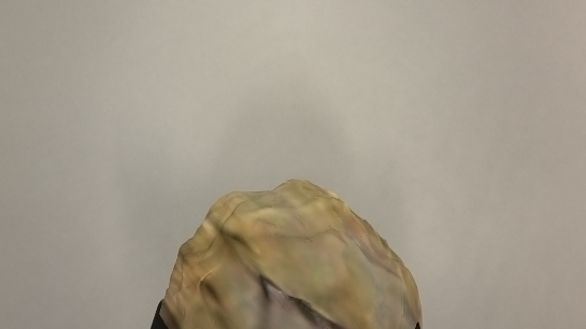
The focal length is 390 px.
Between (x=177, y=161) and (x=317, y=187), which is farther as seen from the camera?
(x=177, y=161)

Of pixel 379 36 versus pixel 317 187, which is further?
pixel 379 36

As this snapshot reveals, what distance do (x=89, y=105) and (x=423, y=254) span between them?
19.5 cm

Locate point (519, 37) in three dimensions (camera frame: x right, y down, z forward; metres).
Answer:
(0.130, -0.073, 0.222)

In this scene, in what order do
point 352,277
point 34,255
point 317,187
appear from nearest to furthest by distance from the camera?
point 352,277
point 317,187
point 34,255

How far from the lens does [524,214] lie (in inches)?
8.58

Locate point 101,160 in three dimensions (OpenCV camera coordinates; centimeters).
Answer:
(-10.0, -0.2, 20.7)

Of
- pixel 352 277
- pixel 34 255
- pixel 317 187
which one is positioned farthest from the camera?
pixel 34 255

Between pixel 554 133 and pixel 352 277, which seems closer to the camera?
pixel 352 277

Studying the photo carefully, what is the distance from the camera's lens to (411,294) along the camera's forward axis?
10.5cm

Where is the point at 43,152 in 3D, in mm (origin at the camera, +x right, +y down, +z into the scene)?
(-130, -6, 205)

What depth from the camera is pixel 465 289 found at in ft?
0.703

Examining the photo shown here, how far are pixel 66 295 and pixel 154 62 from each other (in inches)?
5.05

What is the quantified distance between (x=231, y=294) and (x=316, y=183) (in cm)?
12.6

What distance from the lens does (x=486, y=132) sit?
8.62 inches

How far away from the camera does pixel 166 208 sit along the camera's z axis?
20.8cm

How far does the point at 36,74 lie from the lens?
0.207 metres

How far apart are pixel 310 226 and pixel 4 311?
0.624 ft

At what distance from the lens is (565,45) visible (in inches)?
8.81

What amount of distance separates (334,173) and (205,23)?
0.354ft

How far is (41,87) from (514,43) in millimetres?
260

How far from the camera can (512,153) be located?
21.9 cm

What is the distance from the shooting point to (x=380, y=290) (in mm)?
96
